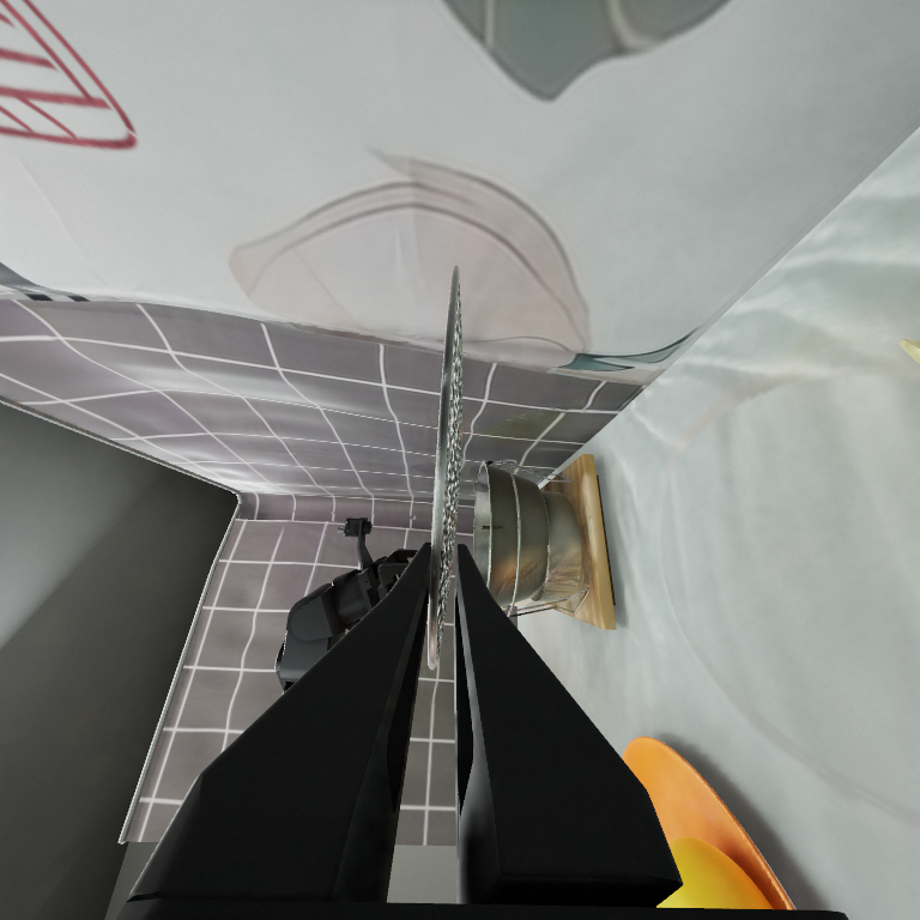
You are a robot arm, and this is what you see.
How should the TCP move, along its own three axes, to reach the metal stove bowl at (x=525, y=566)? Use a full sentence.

Move the gripper 8.6 centimeters right, 19.6 centimeters down and 17.1 centimeters forward.

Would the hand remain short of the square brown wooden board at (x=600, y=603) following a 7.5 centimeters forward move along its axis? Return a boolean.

True

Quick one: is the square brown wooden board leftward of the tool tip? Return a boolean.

False

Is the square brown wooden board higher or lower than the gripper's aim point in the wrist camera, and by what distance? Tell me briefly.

The square brown wooden board is 21.0 centimeters down.

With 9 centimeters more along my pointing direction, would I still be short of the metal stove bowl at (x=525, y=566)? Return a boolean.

True

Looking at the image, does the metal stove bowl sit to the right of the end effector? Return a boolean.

True

